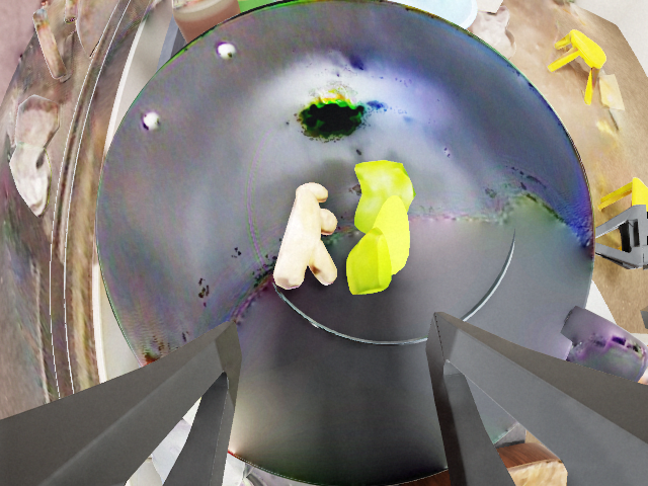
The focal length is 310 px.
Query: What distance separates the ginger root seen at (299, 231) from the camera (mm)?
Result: 239
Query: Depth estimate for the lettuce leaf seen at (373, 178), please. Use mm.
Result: 276
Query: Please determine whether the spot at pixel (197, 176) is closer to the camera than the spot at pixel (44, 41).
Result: yes
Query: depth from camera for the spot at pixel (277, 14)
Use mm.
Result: 221
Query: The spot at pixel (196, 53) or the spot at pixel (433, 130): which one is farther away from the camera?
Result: spot at pixel (433, 130)
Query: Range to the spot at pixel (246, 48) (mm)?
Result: 230
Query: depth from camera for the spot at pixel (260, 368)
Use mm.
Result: 208
